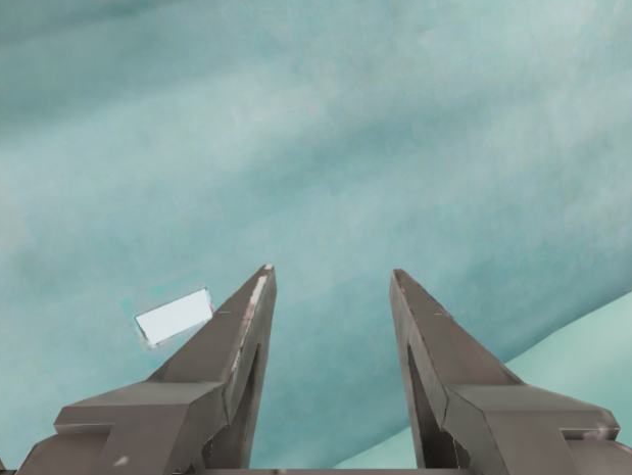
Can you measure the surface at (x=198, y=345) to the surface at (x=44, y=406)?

About 174 millimeters.

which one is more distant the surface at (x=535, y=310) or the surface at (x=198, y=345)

The surface at (x=535, y=310) is the farther one.

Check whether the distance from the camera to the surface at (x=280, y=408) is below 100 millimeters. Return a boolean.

False

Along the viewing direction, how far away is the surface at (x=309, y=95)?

The camera is 245 millimeters from the surface at (x=309, y=95).

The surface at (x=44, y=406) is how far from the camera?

Somewhere near 241 millimeters.

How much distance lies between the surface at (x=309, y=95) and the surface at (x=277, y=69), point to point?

My estimate is 22 millimeters.

